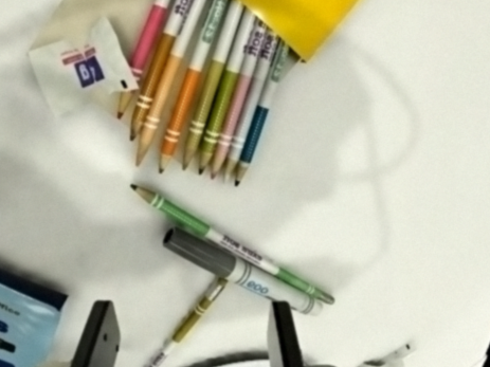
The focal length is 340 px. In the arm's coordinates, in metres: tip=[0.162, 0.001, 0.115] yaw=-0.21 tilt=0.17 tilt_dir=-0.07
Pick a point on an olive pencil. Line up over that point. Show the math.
Olive pencil: at (214, 80)
Spot straight below the gripper: (175, 210)
Gap right in the image ≈ 0.022 m
Gap up in the image ≈ 0.072 m
Image right, in the arm's axes = (cos(yaw), sin(yaw)) = (cos(-0.21), sin(-0.21)) = (0.978, -0.208)
Image up, in the arm's axes = (-sin(yaw), cos(yaw)) = (0.208, 0.978)
Move = gap right × image right + gap up × image up = 0.022 × (0.978, -0.208) + 0.072 × (0.208, 0.978) = (0.036, 0.066) m
Goal = tip + move = (0.162, 0.001) + (0.036, 0.066) = (0.198, 0.067) m
Distance to move = √(0.036² + 0.066²) = 0.075 m
Lined up to begin with (within 0.02 m)? 0.075 ≥ 0.02, so no
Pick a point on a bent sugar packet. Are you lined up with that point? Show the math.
Bent sugar packet: at (74, 76)
Spot straight below the gripper: (175, 210)
Gap right in the image ≈ -0.048 m
Gap up in the image ≈ 0.079 m
Image right, in the arm's axes = (cos(yaw), sin(yaw)) = (cos(-0.21), sin(-0.21)) = (0.978, -0.208)
Image up, in the arm's axes = (-sin(yaw), cos(yaw)) = (0.208, 0.978)
Move = gap right × image right + gap up × image up = -0.048 × (0.978, -0.208) + 0.079 × (0.208, 0.978) = (-0.031, 0.087) m
Goal = tip + move = (0.162, 0.001) + (-0.031, 0.087) = (0.131, 0.088) m
Distance to move = √((-0.031)² + 0.087²) = 0.092 m
Lined up (within 0.02 m)? 0.092 ≥ 0.02, so no
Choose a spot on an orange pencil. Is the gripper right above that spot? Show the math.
Orange pencil: at (175, 131)
Spot straight below the gripper: (175, 210)
Gap right in the image ≈ 0.001 m
Gap up in the image ≈ 0.046 m
Image right, in the arm's axes = (cos(yaw), sin(yaw)) = (cos(-0.21), sin(-0.21)) = (0.978, -0.208)
Image up, in the arm's axes = (-sin(yaw), cos(yaw)) = (0.208, 0.978)
Move = gap right × image right + gap up × image up = 0.001 × (0.978, -0.208) + 0.046 × (0.208, 0.978) = (0.011, 0.045) m
Goal = tip + move = (0.162, 0.001) + (0.011, 0.045) = (0.173, 0.046) m
Distance to move = √(0.011² + 0.045²) = 0.046 m
Lined up (within 0.02 m)? 0.046 ≥ 0.02, so no
